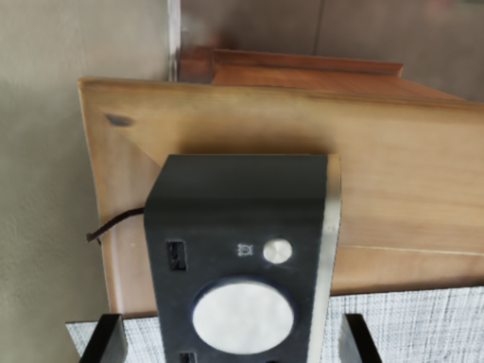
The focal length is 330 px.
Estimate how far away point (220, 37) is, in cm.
73.4
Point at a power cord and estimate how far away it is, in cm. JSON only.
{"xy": [92, 236], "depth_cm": 19.1}
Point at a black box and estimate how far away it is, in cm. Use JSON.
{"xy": [222, 276], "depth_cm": 12.5}
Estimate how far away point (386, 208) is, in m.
0.185
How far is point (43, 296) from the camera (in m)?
0.279
